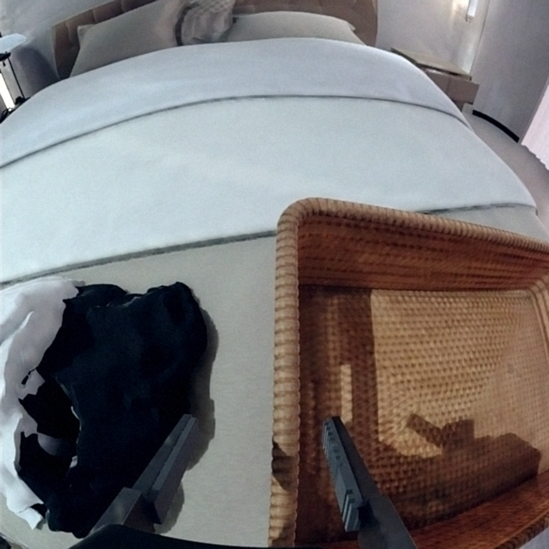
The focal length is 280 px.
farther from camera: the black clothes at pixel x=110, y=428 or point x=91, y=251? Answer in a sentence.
Given the black clothes at pixel x=110, y=428 and point x=91, y=251, the farther one from the lens is point x=91, y=251.

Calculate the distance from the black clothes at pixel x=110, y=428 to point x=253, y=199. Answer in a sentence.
The direct distance between the black clothes at pixel x=110, y=428 and point x=253, y=199 works out to 31.3 centimeters.

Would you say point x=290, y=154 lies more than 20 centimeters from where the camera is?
yes

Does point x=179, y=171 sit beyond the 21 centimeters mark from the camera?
yes

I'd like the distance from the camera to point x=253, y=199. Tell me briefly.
The depth at point x=253, y=199 is 37.2 centimeters.

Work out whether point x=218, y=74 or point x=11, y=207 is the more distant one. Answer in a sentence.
Out of point x=218, y=74 and point x=11, y=207, the one further from the camera is point x=218, y=74.

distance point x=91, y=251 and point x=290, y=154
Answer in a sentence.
Taking depth into account, point x=91, y=251 and point x=290, y=154 are 33.3 centimeters apart.

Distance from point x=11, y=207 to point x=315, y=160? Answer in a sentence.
Point x=11, y=207 lies at a distance from point x=315, y=160 of about 61.7 centimeters.

